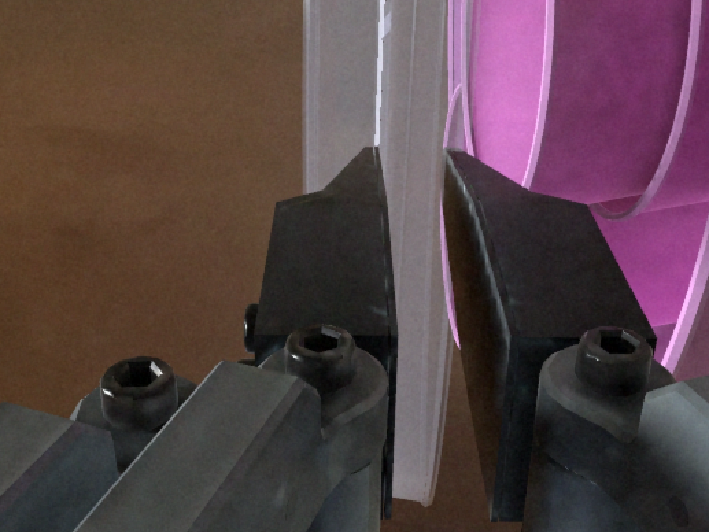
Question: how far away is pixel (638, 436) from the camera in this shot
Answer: 62 mm

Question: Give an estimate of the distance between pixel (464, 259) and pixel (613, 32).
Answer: 66 mm

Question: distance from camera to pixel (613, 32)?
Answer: 152 mm

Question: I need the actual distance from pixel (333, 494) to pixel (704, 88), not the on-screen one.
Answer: 115 mm

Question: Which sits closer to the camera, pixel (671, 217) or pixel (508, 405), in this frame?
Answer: Pixel (508, 405)

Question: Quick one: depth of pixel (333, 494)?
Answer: 69 mm

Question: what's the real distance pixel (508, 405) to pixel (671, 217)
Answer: 177 mm

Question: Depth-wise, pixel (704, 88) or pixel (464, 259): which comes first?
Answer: Pixel (464, 259)

